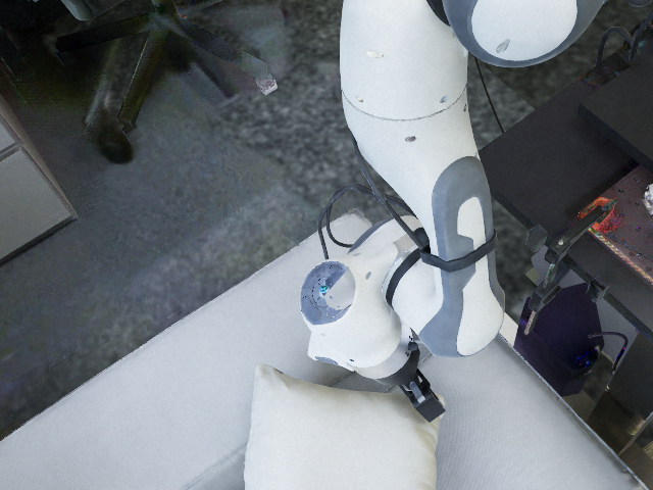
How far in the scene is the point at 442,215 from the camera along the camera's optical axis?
0.675 meters

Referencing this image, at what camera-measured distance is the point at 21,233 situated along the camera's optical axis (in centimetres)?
184.2

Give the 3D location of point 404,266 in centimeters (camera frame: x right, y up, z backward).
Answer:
(8.3, -2.3, -81.0)

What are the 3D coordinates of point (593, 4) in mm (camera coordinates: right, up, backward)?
(174, 157, -495)

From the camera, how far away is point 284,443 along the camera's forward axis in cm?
97.5

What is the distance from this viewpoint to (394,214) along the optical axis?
27.69 inches

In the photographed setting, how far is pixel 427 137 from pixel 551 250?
0.295 m

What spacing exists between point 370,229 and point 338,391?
11.23 inches

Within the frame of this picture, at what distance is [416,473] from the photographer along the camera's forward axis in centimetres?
99.1

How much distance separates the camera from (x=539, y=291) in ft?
3.147

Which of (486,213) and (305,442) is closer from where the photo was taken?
(486,213)

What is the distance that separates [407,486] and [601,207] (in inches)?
16.77

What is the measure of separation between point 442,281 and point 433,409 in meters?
0.305

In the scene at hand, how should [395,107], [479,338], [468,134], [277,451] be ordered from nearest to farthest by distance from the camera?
[395,107] → [468,134] → [479,338] → [277,451]

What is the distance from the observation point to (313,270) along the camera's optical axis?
32.34 inches

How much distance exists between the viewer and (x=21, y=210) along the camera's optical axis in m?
1.788

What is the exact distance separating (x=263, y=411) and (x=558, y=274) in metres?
0.424

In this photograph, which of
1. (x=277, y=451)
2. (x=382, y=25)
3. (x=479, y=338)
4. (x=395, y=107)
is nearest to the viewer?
(x=382, y=25)

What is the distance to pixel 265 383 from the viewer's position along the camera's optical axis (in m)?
1.039

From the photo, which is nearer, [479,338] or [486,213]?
[486,213]

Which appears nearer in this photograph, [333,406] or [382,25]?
[382,25]

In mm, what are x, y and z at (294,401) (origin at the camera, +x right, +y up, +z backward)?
(-43, -208, -1006)

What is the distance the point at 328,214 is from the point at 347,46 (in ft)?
1.364
